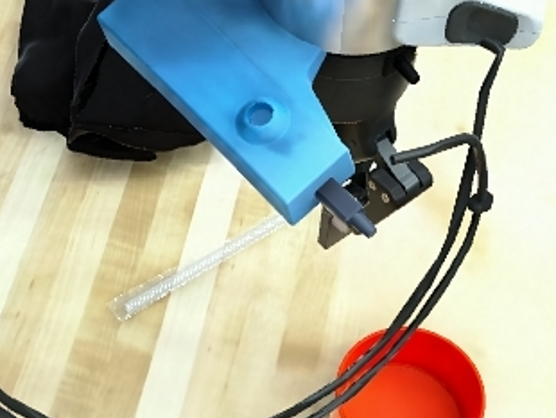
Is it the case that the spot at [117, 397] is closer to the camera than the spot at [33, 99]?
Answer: Yes
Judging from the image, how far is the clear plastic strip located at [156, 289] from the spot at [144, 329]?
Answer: 1.1 inches
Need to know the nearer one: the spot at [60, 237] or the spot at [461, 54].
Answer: The spot at [60, 237]
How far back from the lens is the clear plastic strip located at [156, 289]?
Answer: 26.1 inches
